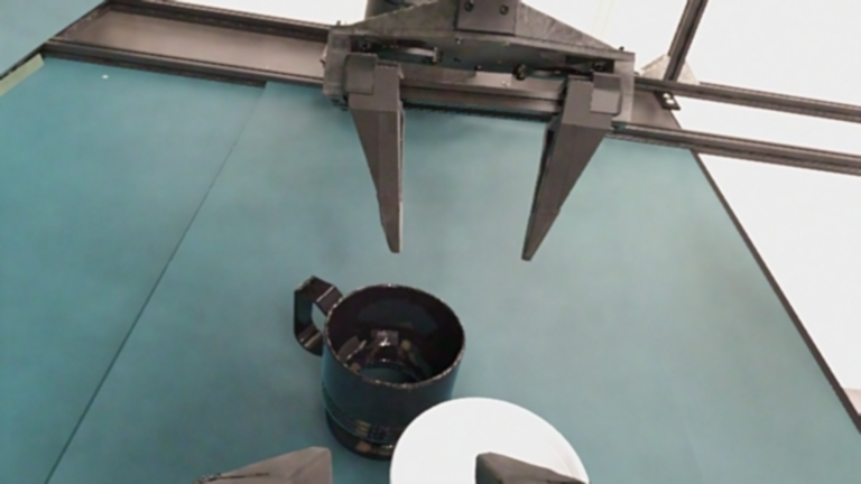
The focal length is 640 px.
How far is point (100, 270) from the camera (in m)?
0.428
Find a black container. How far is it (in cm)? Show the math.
Pixel: (403, 324)
Edge pixels: (365, 458), (383, 283)
Size in the image = √((383 - 365)² + (458 - 283)²) = 176 px
Actual size ≈ 9.4 cm
Distance from the camera = focal length × actual size / size in the image = 640 × 9.4 / 176 = 34.2 cm
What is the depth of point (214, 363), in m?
0.378
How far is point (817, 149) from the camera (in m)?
0.718
